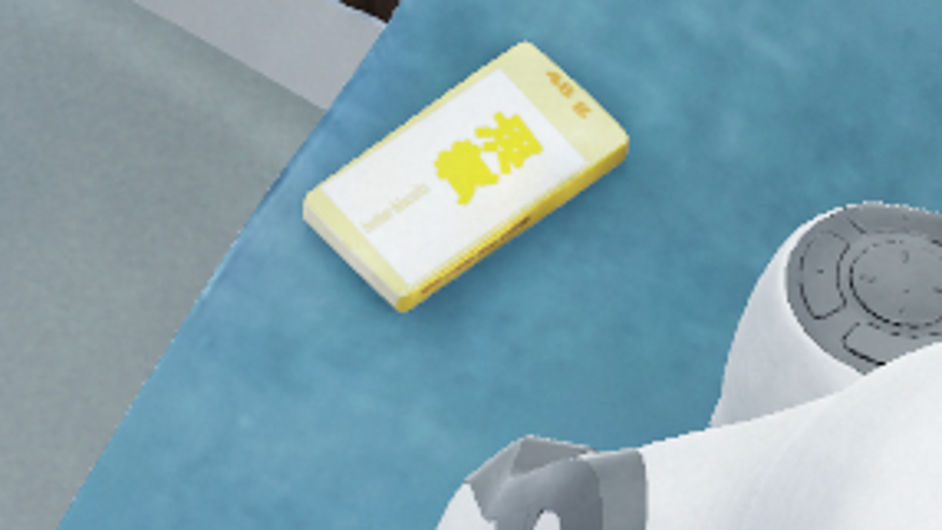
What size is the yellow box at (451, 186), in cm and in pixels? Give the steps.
True span: about 15.1 cm
Endpoints: (346, 261), (583, 92)
Span in the image = sqrt((583 - 346)^2 + (261 - 92)^2) = 291 px
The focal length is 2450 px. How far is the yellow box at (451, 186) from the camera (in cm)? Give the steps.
Distance = focal length * true span / span in the image = 2450 * 15.1 / 291 = 127.1 cm
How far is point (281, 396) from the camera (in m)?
1.17
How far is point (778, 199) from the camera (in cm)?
121.4
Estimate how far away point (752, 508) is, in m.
0.50
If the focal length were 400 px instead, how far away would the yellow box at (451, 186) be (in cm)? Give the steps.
Distance = focal length * true span / span in the image = 400 * 15.1 / 291 = 20.8 cm
